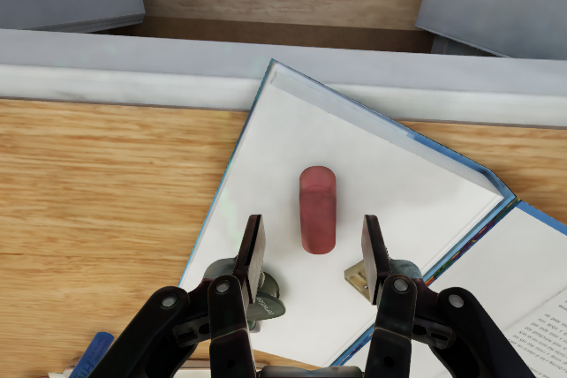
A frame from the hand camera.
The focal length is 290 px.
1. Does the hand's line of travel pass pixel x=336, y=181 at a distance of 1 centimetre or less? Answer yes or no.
No
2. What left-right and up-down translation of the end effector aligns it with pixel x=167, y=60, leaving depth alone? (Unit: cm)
10.4 centimetres to the left / 6.6 centimetres up
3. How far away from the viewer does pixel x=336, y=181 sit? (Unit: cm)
About 16.4 centimetres
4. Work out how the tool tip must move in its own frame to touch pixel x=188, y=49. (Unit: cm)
10.7 centimetres to the left / 6.6 centimetres up / 14.4 centimetres forward
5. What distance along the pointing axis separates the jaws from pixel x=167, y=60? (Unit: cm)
About 9.7 centimetres
